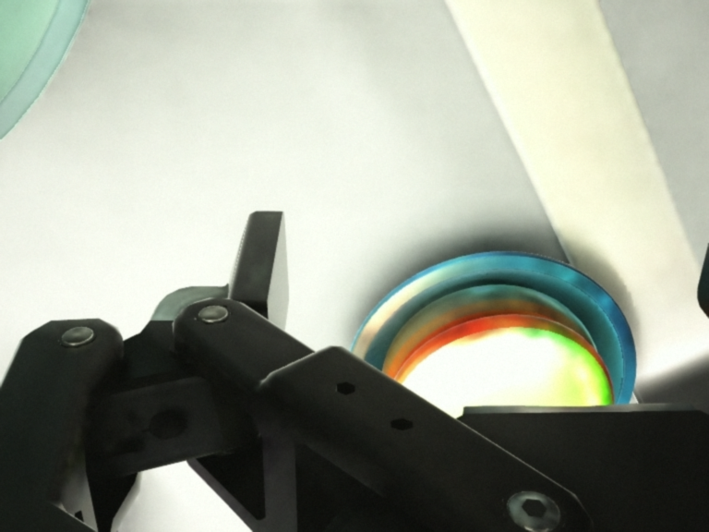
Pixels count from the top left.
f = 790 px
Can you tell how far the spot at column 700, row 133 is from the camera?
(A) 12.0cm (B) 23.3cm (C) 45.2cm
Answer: B
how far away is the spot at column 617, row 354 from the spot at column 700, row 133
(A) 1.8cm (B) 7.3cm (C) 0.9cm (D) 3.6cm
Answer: B
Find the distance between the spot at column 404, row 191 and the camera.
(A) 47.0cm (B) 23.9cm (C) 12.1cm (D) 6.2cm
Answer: B
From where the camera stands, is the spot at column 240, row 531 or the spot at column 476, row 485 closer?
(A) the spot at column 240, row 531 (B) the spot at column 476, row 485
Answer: B
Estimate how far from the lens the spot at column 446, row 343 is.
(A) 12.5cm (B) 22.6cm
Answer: B
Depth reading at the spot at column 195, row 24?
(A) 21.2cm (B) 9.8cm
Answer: A
